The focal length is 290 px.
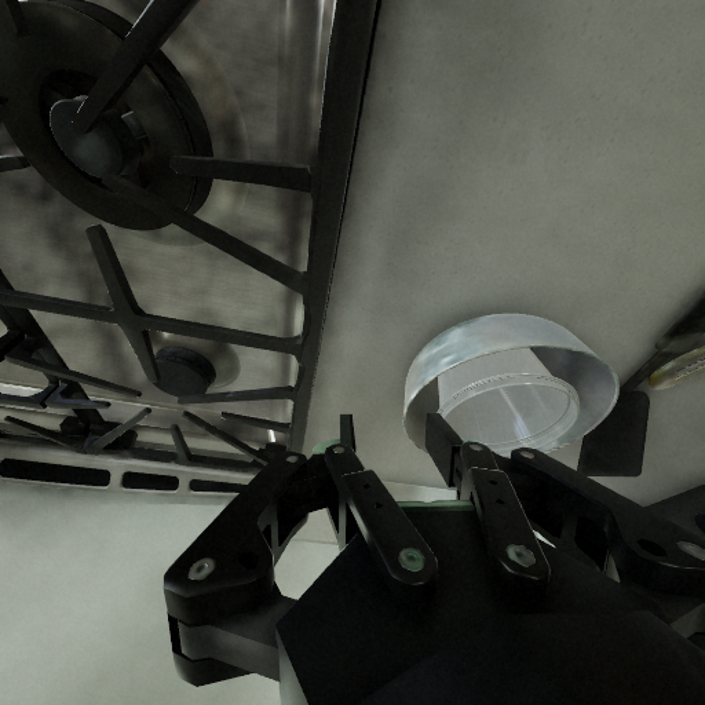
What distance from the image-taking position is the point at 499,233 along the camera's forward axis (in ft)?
0.722

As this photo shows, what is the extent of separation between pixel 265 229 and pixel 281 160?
5.6 cm

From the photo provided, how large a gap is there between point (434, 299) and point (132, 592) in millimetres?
510

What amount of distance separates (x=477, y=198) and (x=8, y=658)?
64.4 cm

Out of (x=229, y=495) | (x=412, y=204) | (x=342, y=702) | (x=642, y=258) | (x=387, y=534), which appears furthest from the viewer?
(x=229, y=495)

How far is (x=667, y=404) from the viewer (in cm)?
34.8

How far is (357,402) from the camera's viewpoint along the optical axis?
1.216 feet

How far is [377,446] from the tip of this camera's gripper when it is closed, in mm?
293

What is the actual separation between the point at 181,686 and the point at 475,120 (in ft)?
1.956

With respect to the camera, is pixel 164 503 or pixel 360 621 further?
pixel 164 503

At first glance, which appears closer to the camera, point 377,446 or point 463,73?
point 463,73

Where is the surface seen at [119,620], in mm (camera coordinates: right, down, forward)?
(-281, 322, 351)

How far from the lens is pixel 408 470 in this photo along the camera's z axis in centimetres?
49.3

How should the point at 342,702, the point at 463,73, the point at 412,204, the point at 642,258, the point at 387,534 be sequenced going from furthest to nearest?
the point at 642,258 > the point at 412,204 > the point at 463,73 > the point at 387,534 > the point at 342,702

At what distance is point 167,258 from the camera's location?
274 mm

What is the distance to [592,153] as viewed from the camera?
0.604 ft

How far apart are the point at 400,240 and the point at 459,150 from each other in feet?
0.216

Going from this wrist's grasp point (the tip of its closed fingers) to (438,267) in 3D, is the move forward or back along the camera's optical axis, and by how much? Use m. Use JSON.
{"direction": "forward", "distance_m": 0.072}

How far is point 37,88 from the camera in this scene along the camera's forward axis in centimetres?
16.7

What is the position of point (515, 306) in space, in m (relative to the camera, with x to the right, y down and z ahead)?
(0.147, -0.042, 0.263)

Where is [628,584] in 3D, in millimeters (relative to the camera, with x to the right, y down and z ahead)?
(70, 59, 74)

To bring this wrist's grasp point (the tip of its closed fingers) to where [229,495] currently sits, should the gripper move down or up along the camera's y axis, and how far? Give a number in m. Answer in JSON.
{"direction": "down", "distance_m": 0.164}

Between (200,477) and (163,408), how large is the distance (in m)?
0.116

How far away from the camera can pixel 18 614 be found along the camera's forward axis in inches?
13.32

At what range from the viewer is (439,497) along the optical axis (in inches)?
20.49

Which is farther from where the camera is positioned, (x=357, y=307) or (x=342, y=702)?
(x=357, y=307)

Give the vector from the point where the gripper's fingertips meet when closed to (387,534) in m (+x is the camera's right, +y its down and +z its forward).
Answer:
(-0.012, 0.001, -0.097)
